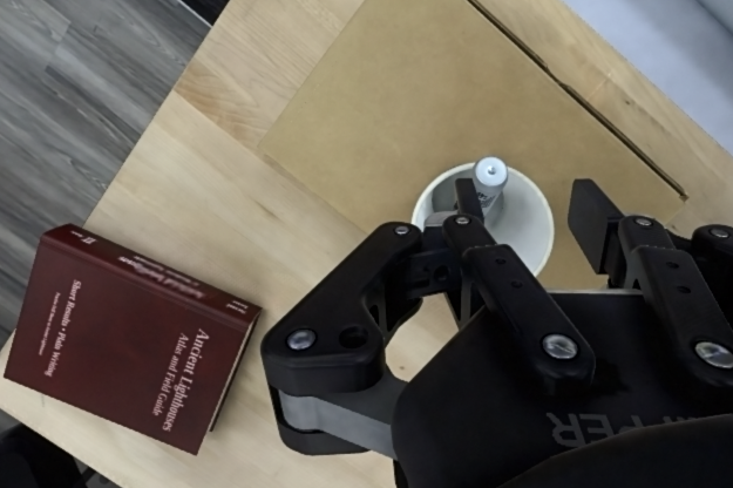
- What does the dark red book at (121, 309) measure across?
- 249 millimeters.
- At what distance from the camera does the dark red book at (121, 309) appear?
- 452 millimeters.
